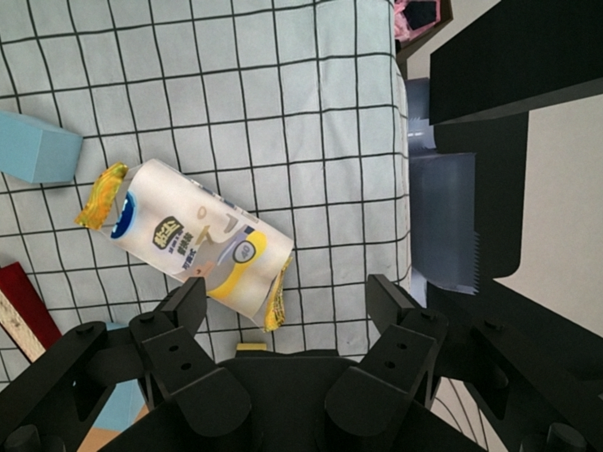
What distance separates pixel (302,221) from the camera? Answer in centimetres.
29.4 centimeters.
Please tell me the depth of pixel (253,105) as seen from the camera. Answer in centimetres.
26.7 centimeters.
Estimate the distance between the camera and pixel (465,42). Answer in centimetres.
47.2 centimeters.
Depth estimate for the white package seen at (239,255), please. Answer in centimetres.
25.0 centimeters.
camera to the small light blue block seen at (22,143) distance pls
Answer in centimetres.
21.0 centimeters.
need distance the white package seen at (239,255) to the small light blue block seen at (22,143)
Answer in centimetres.
21.0 centimeters.
Depth check: is pixel (240,135) in front of pixel (69,427) from the camera's point of view? Answer yes or no.
No.
Report the depth value at pixel (38,12). Answer in centimetres.
23.1 centimeters.
